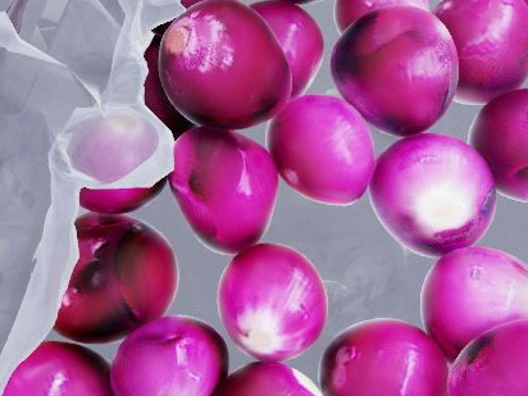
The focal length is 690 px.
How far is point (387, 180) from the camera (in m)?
0.480
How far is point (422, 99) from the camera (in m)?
0.467
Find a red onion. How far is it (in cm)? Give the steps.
Location: (409, 44)
Edges: (353, 22), (444, 113)
Span in the image = √((444 − 353)² + (113 − 22)²) = 129 px
Actual span ≈ 8.9 cm
Depth = focal length × actual span / span in the image = 690 × 8.9 / 129 = 47.6 cm
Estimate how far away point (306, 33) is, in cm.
50.2
